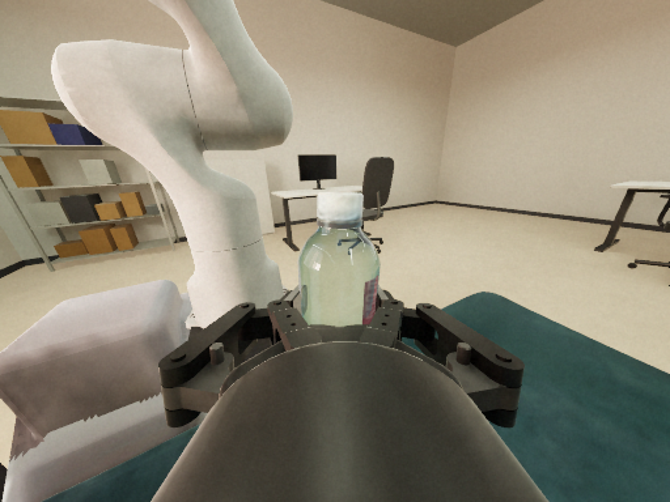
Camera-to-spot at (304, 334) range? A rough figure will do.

8cm

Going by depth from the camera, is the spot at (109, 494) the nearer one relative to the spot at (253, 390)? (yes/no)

no

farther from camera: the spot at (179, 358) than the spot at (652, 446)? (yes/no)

no

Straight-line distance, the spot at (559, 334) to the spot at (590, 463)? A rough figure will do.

20cm

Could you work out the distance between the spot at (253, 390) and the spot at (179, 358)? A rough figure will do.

6cm

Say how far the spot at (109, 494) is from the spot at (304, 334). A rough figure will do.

28cm

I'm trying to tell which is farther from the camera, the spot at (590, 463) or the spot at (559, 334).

the spot at (559, 334)

